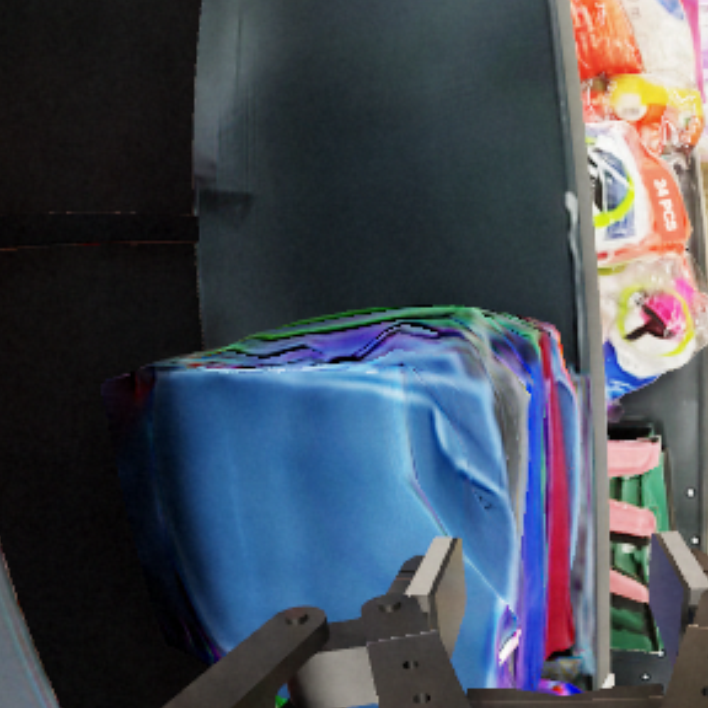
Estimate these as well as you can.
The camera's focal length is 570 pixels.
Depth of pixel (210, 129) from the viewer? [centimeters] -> 58.9
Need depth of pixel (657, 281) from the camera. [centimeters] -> 59.8
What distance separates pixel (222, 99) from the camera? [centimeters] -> 57.6
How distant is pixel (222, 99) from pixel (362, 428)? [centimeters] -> 45.9
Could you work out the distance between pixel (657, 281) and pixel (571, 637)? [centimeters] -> 43.9
